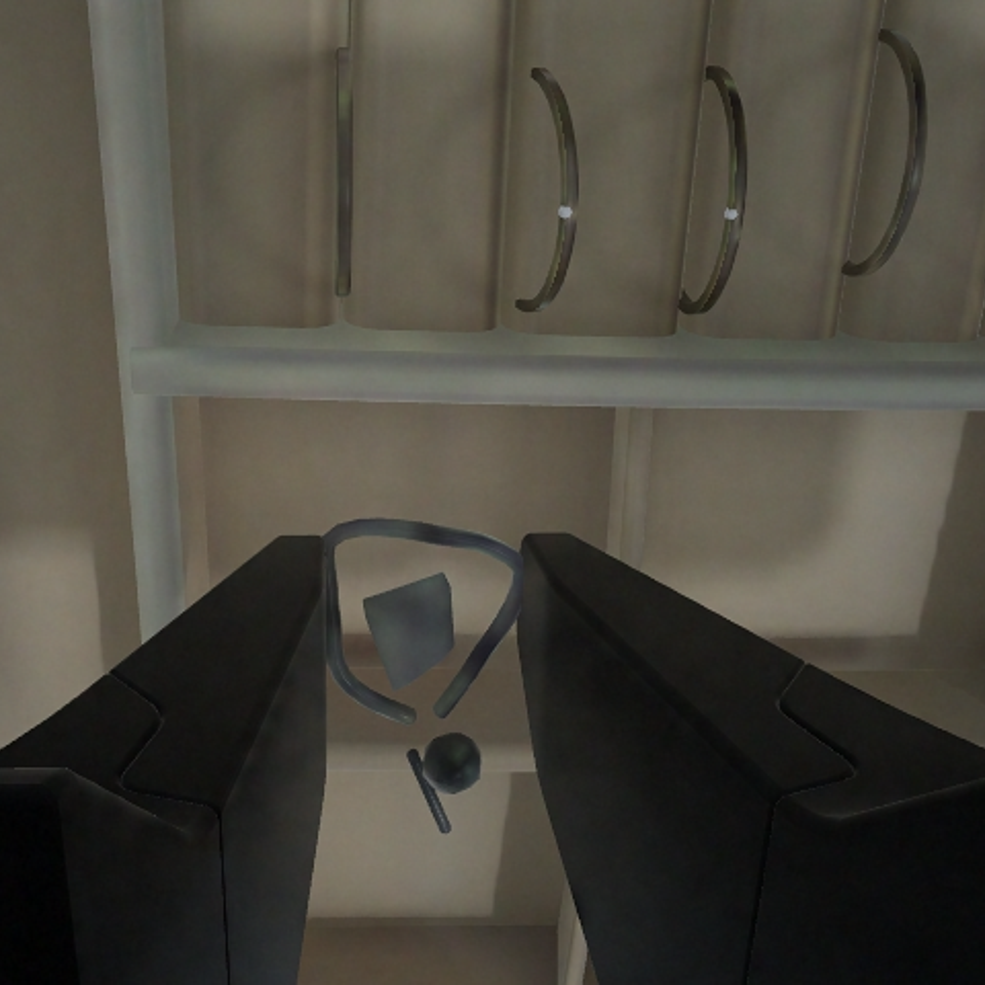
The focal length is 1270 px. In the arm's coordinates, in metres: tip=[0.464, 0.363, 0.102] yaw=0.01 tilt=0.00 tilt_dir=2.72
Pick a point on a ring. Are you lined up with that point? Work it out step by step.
Ring: pixel (341, 83)
Spot straight below the gripper: (388, 457)
Offset right in the image ≈ -0.006 m
Offset up in the image ≈ 0.042 m
Image right, in the arm's axes = (cos(yaw), sin(yaw)) = (cos(0.01), sin(0.01)) = (1.000, 0.010)
Image up, in the arm's axes = (-sin(yaw), cos(yaw)) = (-0.010, 1.000)
Move = offset right * image right + offset up * image up = -0.006 * (1.000, 0.010) + 0.042 * (-0.010, 1.000) = (-0.006, 0.042) m
Goal = tip + move = (0.464, 0.363) + (-0.006, 0.042) = (0.458, 0.405) m
Distance to move = sqrt((-0.006)^2 + 0.042^2) = 0.042 m
Lined up (within 0.02 m)? 0.042 >= 0.02, so no
